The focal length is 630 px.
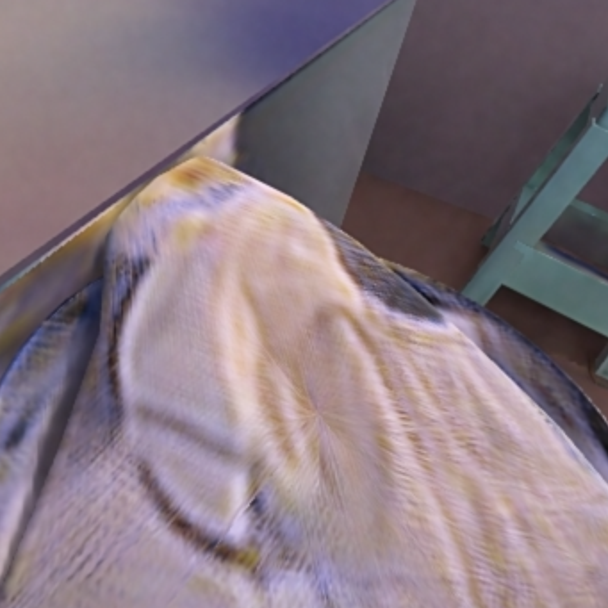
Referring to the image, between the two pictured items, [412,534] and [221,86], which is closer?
[412,534]

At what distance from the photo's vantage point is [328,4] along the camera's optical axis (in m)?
0.593

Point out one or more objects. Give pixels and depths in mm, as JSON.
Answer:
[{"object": "cloth", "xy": [345, 476], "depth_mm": 213}]

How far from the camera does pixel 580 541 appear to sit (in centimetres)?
22.8

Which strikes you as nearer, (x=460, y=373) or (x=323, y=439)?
(x=323, y=439)

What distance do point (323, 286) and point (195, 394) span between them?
9.2 cm

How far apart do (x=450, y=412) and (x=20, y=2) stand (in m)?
0.405

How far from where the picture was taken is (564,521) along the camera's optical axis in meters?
0.232

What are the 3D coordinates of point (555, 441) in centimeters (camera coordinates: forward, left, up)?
(26.9, -9.9, -5.5)

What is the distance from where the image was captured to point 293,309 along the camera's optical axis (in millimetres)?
268

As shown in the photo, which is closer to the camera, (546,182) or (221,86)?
(221,86)

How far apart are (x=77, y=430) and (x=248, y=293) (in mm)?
91

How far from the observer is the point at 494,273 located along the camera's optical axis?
1.321 m

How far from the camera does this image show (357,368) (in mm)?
255

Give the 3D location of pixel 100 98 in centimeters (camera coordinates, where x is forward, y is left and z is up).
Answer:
(34.0, 11.4, 11.5)

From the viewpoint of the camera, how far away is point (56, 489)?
192 mm

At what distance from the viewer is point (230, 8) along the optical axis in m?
0.522

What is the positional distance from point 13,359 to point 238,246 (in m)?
0.109
